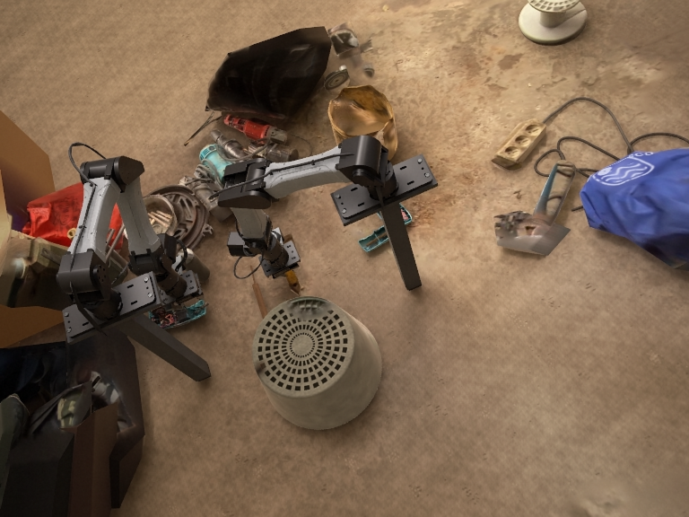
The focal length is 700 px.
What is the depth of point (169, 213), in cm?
210.7
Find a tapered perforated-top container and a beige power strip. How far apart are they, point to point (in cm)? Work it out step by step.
Tapered perforated-top container: at (309, 389), depth ≈ 162.1 cm
Beige power strip: at (532, 129), depth ≈ 197.7 cm
Offset across the image ≈ 90.1 cm
Depth offset = 197.7 − 162.1 = 35.6 cm
Total distance = √(offset across the image² + depth offset²) = √(90.1² + 35.6²) = 96.9 cm
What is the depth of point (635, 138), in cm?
193.0
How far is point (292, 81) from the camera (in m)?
2.105
